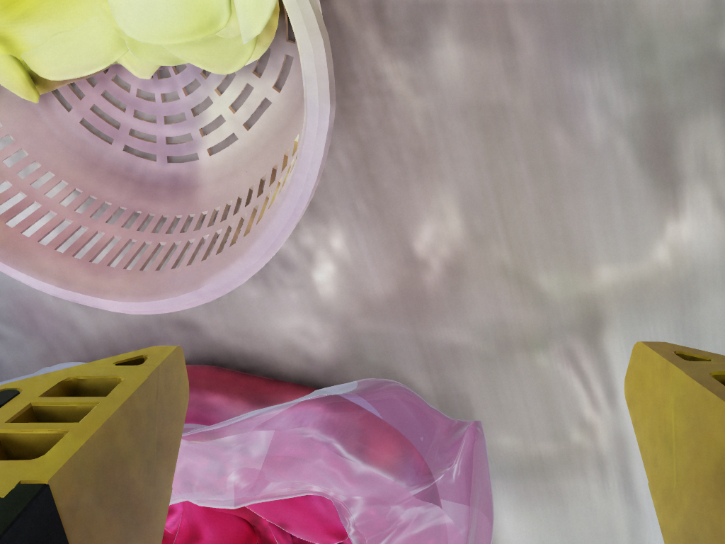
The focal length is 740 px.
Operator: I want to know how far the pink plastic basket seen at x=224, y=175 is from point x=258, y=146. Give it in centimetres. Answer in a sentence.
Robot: The direct distance between the pink plastic basket seen at x=224, y=175 and point x=258, y=146 works out to 2.4cm.
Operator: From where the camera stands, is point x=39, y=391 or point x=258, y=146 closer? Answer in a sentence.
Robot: Between point x=39, y=391 and point x=258, y=146, the one closer to the camera is point x=39, y=391.
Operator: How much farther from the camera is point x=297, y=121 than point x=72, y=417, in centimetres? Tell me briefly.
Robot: Point x=297, y=121 is farther from the camera than point x=72, y=417 by 17.9cm.
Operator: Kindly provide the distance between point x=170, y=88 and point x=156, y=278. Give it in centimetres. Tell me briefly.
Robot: distance from point x=170, y=88 to point x=156, y=278 is roughly 8.7cm
